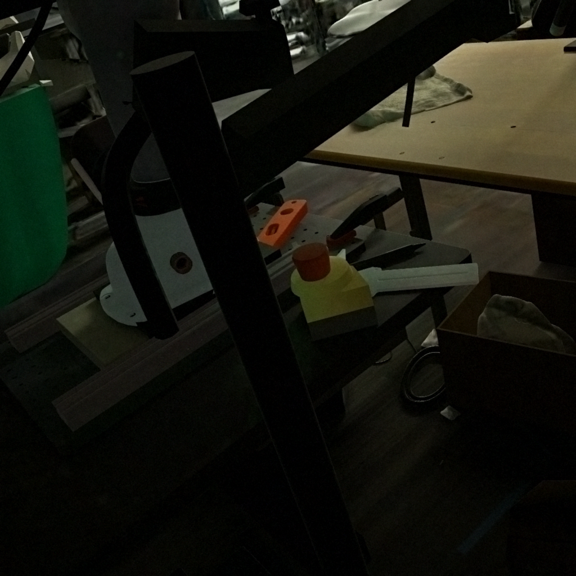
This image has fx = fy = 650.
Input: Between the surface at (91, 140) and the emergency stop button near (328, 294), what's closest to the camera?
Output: It's the emergency stop button near (328, 294).
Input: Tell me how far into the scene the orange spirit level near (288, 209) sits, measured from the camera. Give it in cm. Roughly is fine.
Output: Depth: 99 cm.
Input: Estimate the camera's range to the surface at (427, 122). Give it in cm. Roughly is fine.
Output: 113 cm from the camera.
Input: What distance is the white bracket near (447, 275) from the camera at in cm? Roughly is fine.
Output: The camera is 76 cm from the white bracket near (447, 275).
